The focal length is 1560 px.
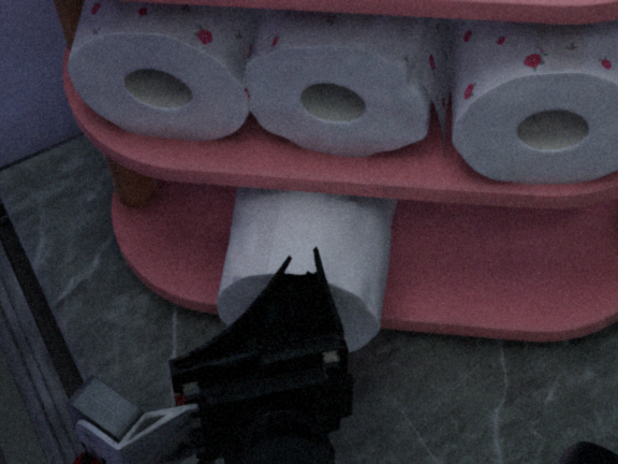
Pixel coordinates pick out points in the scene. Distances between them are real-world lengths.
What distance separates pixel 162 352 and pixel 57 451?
9.9 cm

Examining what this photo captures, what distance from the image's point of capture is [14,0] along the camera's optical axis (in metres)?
1.10

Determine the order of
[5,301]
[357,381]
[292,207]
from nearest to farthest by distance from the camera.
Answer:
[292,207] → [357,381] → [5,301]

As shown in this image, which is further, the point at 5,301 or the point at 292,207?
the point at 5,301

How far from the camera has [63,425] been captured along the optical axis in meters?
1.08

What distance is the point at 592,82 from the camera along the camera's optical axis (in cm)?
83.0

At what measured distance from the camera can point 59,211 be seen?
116.4cm

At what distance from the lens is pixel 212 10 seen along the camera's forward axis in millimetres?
881

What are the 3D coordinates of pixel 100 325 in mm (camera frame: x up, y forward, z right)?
(-67, 1107, -149)

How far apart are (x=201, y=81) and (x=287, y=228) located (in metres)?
0.10

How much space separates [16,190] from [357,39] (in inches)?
16.44

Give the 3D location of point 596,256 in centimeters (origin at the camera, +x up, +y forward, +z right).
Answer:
(-1.7, 107.6, 19.7)

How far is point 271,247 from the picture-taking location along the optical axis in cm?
92.6

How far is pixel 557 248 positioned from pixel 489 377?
0.333 ft

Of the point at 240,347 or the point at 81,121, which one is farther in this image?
the point at 81,121

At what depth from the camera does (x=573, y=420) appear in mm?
1042

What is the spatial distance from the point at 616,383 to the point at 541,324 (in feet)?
0.21

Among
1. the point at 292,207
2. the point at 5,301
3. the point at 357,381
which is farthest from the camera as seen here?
the point at 5,301

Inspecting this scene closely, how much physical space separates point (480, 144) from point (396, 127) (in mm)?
51

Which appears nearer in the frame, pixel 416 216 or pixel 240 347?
pixel 240 347

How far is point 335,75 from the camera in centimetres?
87.0

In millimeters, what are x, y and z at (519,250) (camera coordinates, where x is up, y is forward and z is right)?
(-13, 1083, 146)

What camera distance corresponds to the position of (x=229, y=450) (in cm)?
86.0
